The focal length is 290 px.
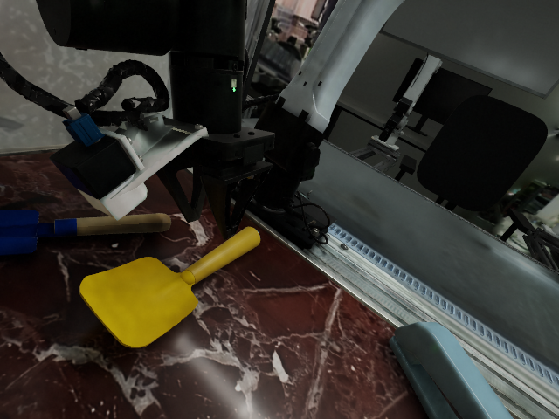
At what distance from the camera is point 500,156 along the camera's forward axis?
1532 millimetres

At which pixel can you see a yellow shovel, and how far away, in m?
[156, 307], 0.246 m

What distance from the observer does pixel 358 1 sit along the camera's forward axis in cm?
32.2

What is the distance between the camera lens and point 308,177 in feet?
1.36

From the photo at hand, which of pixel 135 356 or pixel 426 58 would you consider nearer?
pixel 135 356

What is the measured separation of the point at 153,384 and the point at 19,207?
23.0 centimetres

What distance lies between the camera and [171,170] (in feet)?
0.86

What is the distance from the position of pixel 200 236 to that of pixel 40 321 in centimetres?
17.0

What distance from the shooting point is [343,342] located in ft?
1.00

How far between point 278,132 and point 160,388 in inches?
11.34

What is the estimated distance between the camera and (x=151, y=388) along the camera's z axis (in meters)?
0.21

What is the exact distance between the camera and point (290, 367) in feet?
0.85

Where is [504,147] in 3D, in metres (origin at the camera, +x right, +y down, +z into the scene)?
(1.177, -0.327, 1.518)

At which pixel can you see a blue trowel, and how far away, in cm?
[19, 226], 26.9 cm

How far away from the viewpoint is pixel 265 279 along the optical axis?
0.34m

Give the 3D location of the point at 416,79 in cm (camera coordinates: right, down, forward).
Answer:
(42.6, -40.4, 90.4)

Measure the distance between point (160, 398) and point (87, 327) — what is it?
7.9 centimetres

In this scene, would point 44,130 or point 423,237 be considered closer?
point 44,130

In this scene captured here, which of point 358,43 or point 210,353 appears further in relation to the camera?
point 358,43
